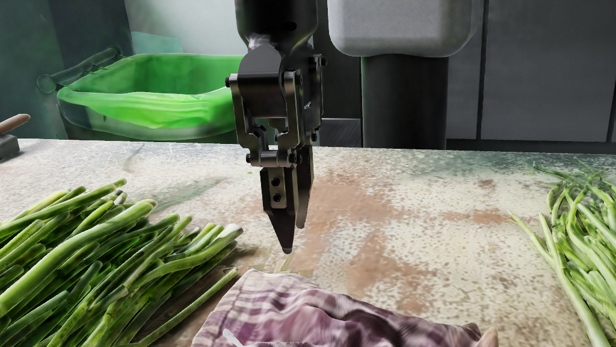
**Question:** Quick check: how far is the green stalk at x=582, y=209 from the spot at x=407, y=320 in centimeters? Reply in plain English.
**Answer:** In the real scene, the green stalk at x=582, y=209 and the spot at x=407, y=320 are separated by 21 cm, point to point.

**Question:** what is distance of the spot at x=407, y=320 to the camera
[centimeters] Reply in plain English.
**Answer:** The spot at x=407, y=320 lies at roughly 31 cm from the camera.

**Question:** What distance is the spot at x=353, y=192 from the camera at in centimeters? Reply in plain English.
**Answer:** The camera is separated from the spot at x=353, y=192 by 53 cm.

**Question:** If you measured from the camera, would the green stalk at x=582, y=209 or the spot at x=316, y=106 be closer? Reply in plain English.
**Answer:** For the green stalk at x=582, y=209 versus the spot at x=316, y=106, closer to the camera is the spot at x=316, y=106.

